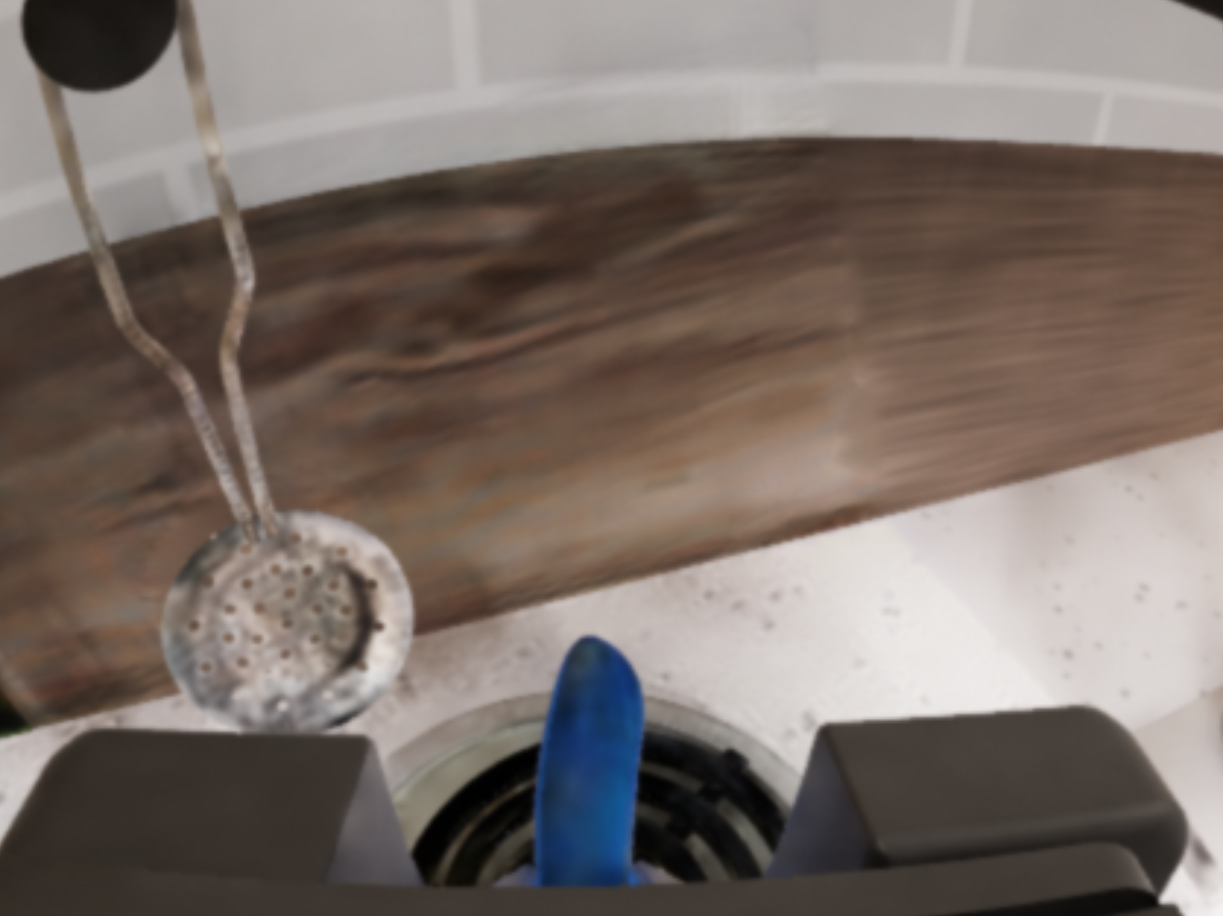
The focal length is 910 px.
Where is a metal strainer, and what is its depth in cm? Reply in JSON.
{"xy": [296, 715], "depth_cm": 16.8}
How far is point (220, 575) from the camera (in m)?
0.152
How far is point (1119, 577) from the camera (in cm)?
26.9
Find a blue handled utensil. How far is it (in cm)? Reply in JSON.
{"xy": [612, 724], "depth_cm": 16.2}
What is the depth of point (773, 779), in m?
0.210
